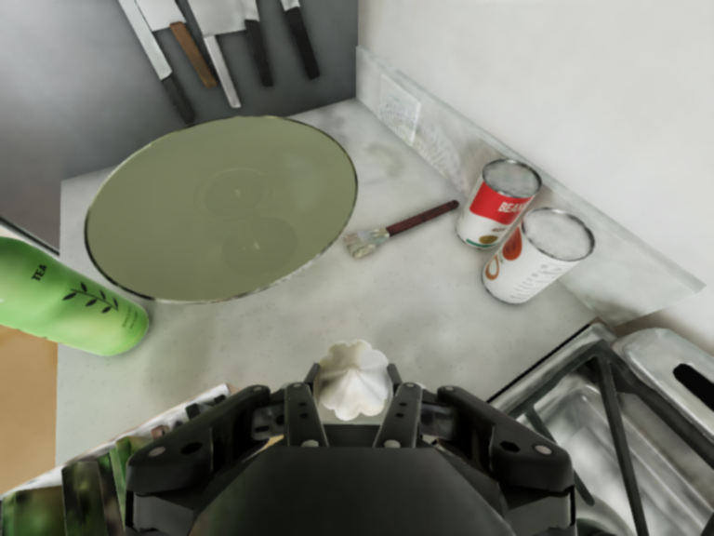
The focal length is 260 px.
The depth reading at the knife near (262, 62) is 19 inches.
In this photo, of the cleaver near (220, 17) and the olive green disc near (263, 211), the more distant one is the cleaver.
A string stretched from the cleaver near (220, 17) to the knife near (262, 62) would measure 3 inches.
